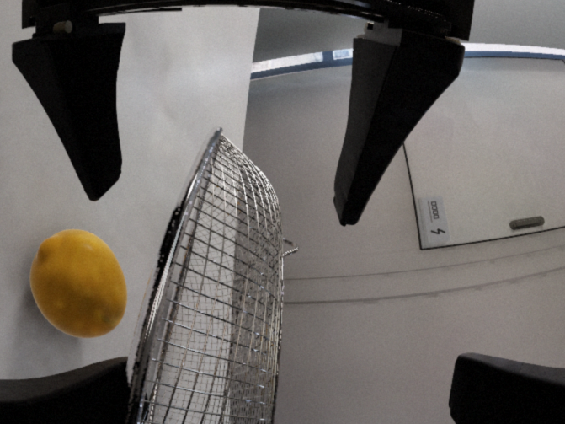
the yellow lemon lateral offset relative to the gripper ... 10.7 cm left
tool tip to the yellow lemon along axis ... 3.7 cm
